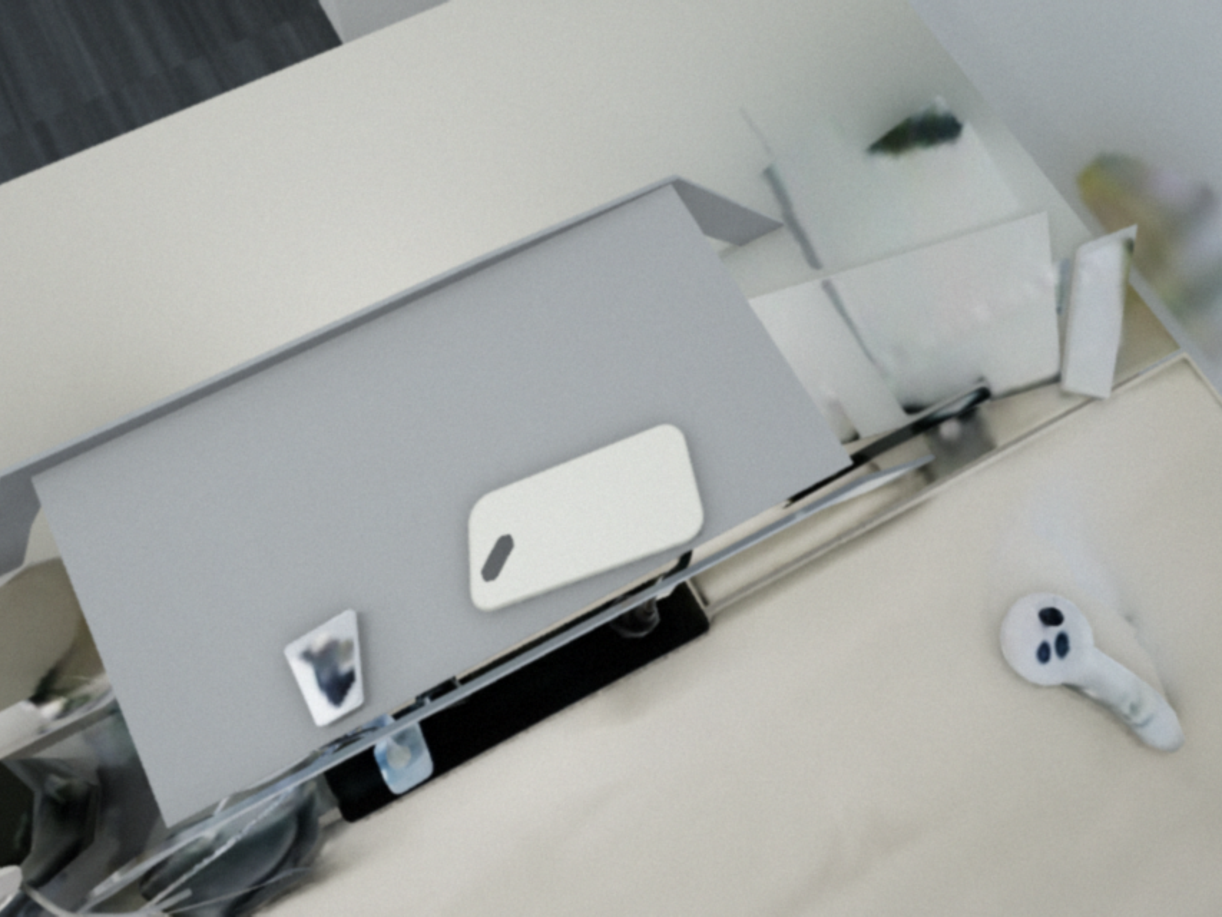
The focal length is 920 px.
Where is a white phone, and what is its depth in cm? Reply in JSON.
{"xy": [618, 517], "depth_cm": 52.7}
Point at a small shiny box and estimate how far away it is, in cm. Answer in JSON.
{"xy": [317, 671], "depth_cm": 49.4}
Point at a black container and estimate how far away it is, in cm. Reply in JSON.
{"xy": [5, 795], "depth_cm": 54.9}
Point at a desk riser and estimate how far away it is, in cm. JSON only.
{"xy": [486, 393], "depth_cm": 56.0}
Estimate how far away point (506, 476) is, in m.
0.545
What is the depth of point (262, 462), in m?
0.544
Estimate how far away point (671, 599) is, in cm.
66.8
